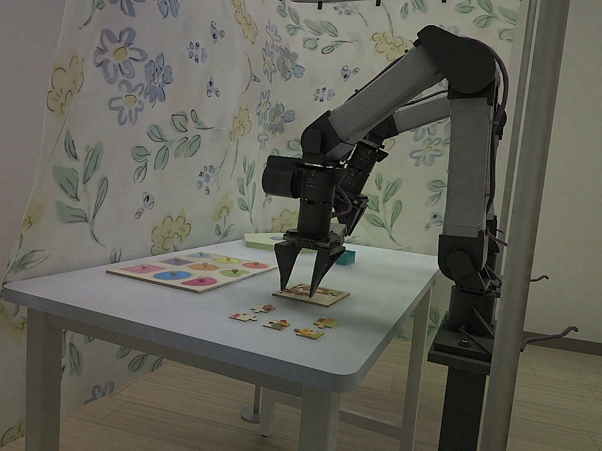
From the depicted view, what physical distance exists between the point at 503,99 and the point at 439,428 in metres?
1.552

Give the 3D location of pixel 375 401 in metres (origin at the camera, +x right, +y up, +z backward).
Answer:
(0.327, -0.772, -2.000)

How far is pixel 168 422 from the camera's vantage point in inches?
67.13

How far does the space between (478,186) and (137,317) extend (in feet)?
1.699

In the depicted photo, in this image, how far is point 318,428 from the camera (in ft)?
1.843

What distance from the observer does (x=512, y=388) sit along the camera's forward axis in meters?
0.398

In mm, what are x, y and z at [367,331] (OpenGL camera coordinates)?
(98, -156, -670)

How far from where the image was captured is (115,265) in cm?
94.8

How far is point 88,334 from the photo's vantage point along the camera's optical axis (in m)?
0.724

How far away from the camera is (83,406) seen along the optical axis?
69.65 inches

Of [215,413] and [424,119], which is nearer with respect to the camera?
[424,119]

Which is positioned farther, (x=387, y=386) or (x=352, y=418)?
(x=387, y=386)

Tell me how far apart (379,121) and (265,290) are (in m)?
0.367

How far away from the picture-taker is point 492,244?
1054 millimetres

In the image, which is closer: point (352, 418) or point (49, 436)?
point (49, 436)

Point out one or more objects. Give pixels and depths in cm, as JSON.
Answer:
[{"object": "wooden shape peg board", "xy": [200, 264], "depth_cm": 96.0}, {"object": "wooden lion puzzle tray", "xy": [320, 297], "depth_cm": 82.1}]

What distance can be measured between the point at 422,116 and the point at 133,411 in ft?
4.989

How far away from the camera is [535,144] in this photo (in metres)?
0.374
